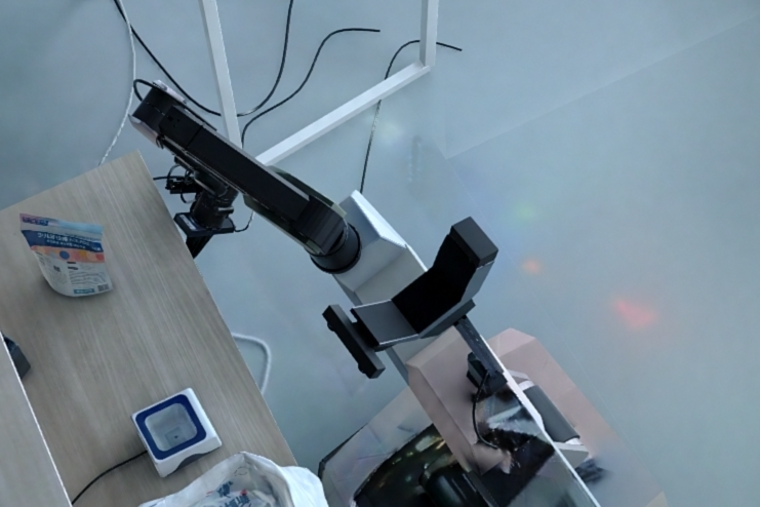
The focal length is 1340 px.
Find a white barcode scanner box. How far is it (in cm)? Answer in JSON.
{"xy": [191, 437], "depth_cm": 209.1}
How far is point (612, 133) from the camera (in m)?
3.194
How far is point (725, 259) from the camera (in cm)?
301.0
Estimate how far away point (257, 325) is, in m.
3.040
